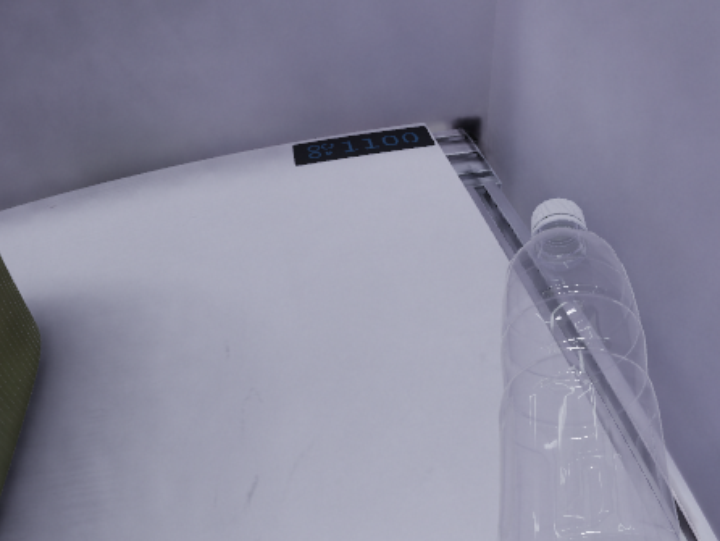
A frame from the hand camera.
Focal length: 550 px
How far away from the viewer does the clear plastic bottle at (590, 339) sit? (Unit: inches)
7.6
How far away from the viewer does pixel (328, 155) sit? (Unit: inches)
16.6
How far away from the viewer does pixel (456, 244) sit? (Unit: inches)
13.2
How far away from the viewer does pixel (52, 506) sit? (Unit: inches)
8.8
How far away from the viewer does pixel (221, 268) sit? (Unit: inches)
13.2
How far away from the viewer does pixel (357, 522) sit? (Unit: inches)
8.4
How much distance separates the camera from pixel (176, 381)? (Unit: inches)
10.8
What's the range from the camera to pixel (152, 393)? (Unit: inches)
10.6
